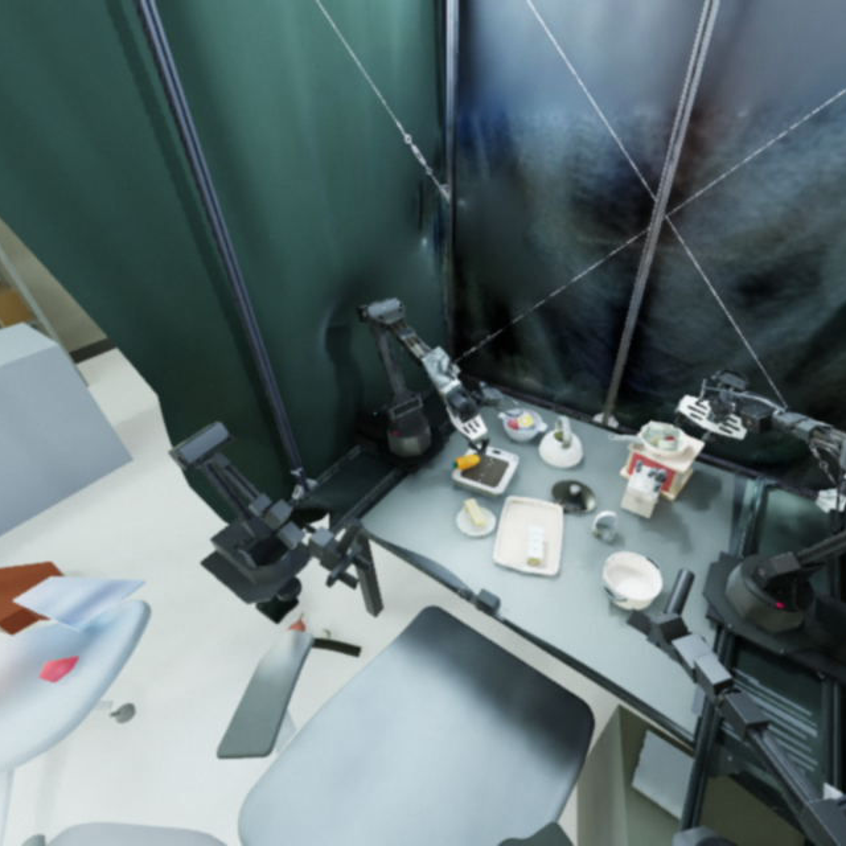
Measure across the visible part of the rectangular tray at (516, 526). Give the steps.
Real size ≈ 15.5 cm
Edge pixels: (498, 529), (561, 540)
Apparent size = √((561 - 498)² + (540 - 529)²) = 64 px
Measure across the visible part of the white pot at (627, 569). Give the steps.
Real size ≈ 12.6 cm
Edge pixels: (602, 580), (662, 580)
Apparent size = 662 - 602 = 60 px
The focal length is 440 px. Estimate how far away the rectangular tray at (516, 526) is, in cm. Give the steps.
Distance from the camera = focal length · real size / apparent size = 440 · 15.5 / 64 = 106.6 cm
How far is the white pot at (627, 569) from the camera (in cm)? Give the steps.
Distance from the camera = focal length · real size / apparent size = 440 · 12.6 / 60 = 92.4 cm
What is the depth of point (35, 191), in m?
0.61
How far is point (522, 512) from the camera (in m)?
1.15
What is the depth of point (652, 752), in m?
0.89
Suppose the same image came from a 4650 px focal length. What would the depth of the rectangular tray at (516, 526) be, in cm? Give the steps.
Distance from the camera = focal length · real size / apparent size = 4650 · 15.5 / 64 = 1126.2 cm
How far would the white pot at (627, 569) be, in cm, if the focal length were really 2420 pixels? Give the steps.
Distance from the camera = focal length · real size / apparent size = 2420 · 12.6 / 60 = 508.2 cm
